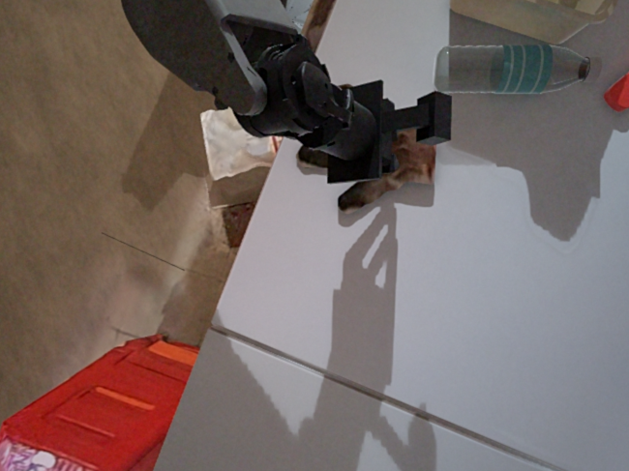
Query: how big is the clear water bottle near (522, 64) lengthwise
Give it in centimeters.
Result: 19 centimeters
